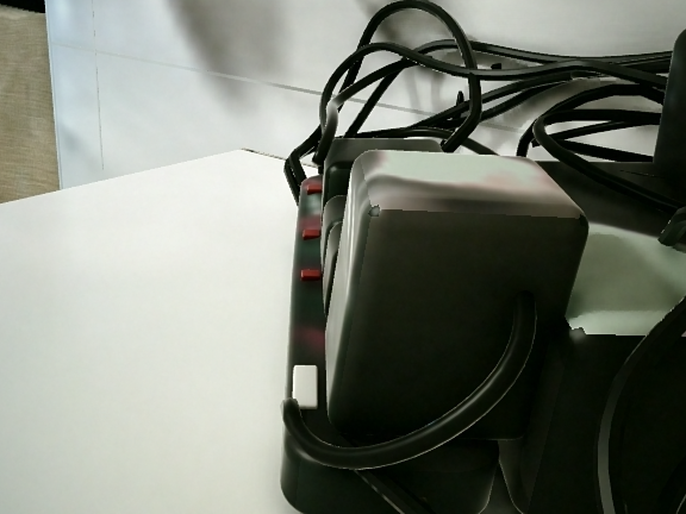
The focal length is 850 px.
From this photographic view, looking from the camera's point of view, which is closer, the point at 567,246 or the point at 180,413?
the point at 567,246

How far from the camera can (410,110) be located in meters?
0.564

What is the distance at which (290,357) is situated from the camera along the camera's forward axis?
0.300 m

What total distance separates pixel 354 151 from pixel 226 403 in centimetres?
14.6

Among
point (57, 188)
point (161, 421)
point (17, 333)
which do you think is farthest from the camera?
point (57, 188)

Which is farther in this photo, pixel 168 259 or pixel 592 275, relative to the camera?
pixel 168 259

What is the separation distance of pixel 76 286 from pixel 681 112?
280mm

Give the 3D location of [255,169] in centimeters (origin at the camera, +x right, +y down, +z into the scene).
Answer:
(-6.3, -6.3, 61.3)

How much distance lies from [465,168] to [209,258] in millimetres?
225

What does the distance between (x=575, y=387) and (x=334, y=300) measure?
0.087m

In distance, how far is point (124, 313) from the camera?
37.9cm

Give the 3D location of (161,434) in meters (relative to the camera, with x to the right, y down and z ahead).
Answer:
(-0.061, 0.060, 0.290)

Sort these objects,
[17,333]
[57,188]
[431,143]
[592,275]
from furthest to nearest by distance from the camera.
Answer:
[57,188] → [431,143] → [17,333] → [592,275]

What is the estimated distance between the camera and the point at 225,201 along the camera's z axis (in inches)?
21.20

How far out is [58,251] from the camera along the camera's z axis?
44.6 centimetres

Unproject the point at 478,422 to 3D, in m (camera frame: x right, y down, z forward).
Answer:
(0.039, 0.048, 0.242)

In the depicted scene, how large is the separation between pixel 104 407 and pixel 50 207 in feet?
0.790

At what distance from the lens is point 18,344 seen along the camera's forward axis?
13.70 inches

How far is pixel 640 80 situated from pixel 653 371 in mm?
200

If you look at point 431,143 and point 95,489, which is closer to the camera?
point 95,489

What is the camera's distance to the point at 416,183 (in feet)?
0.758

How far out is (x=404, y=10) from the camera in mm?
529

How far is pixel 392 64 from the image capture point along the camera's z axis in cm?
51.0
